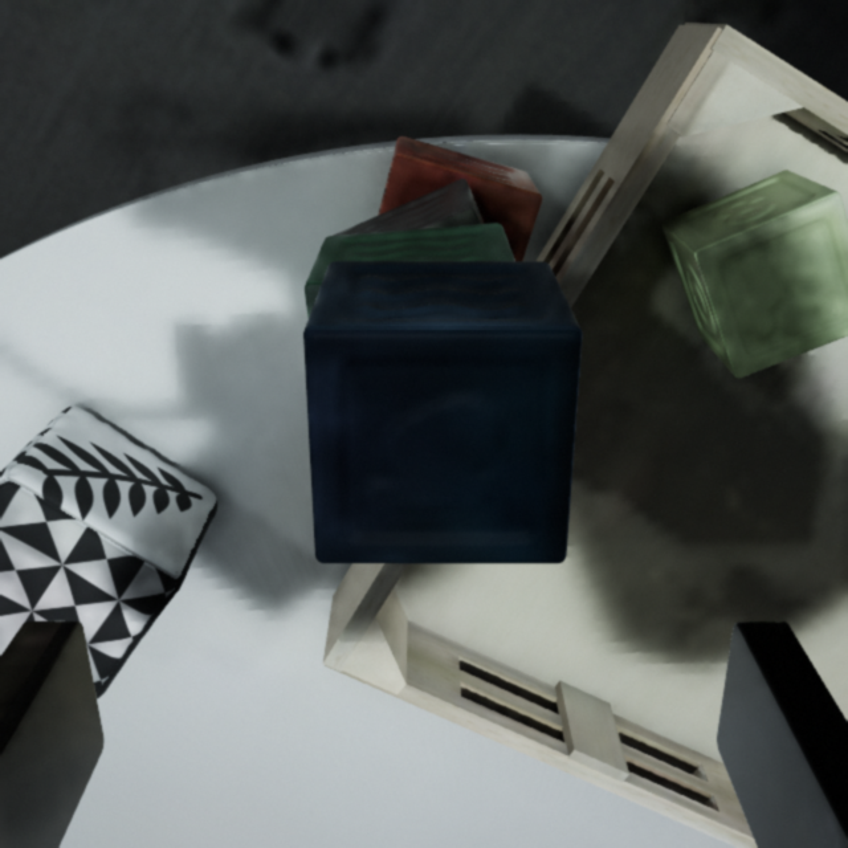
Query: Work out how far the gripper fingertips are from the point at column 531, row 712. Use inches.
Result: 12.9 inches
Query: What's the straight-line gap from fingertip to the blue block at column 396, row 398 in inches?
Result: 2.3 inches
Query: remaining gripper advance to the green toy block at column 734, row 276 in inches?
Result: 8.4 inches
Query: what's the forward distance to the point at column 457, row 815 from the fingertips along the tool axis
Use inches.
Result: 10.6 inches
Query: Tell me how much farther the gripper must advance to line up with the point at column 106, row 733. Use inches.
Result: 10.6 inches
Query: need to line the fingers up with the green toy block at column 734, row 276, which way, left or right?
Result: Right
Query: If the gripper were to line up with the point at column 106, row 733, would it shift left or right?
Result: Left
